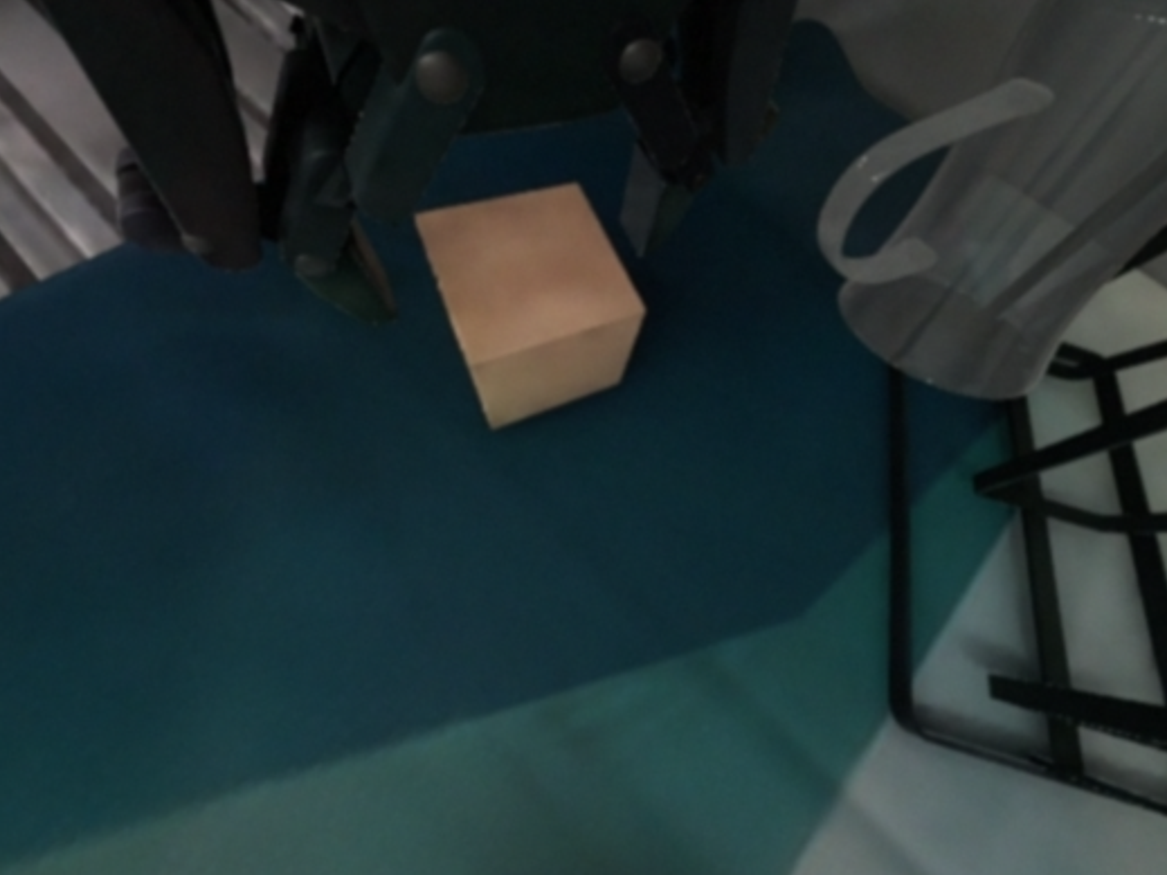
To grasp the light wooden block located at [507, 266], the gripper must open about six centimetres.
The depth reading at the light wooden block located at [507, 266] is fifteen centimetres.
